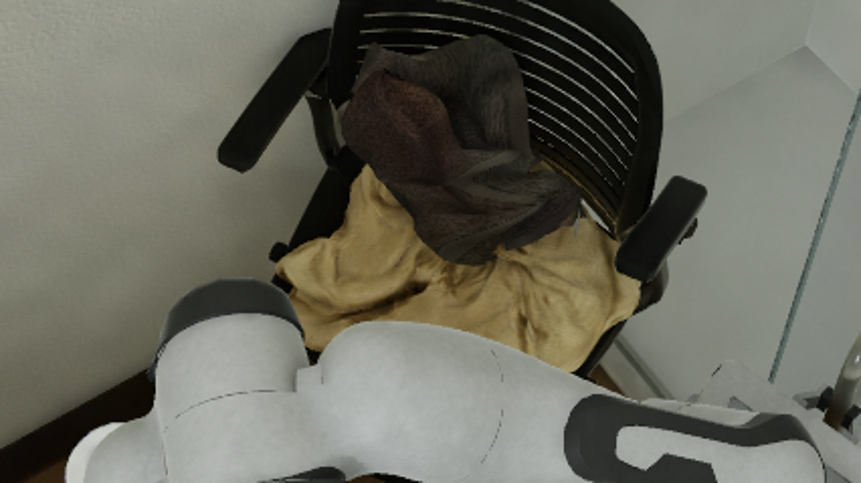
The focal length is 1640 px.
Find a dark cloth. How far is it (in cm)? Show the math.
Pixel: (435, 122)
Opposite edges: (384, 183), (527, 114)
Apparent size = √((527 − 384)² + (183 − 114)²) = 159 px
Real size ≈ 20.6 cm
Distance from the camera = focal length × real size / apparent size = 1640 × 20.6 / 159 = 212.5 cm
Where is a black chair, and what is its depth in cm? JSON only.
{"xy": [643, 225], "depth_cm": 194.3}
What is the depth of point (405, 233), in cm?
219.5
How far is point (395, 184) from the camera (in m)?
2.12
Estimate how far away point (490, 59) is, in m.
2.12
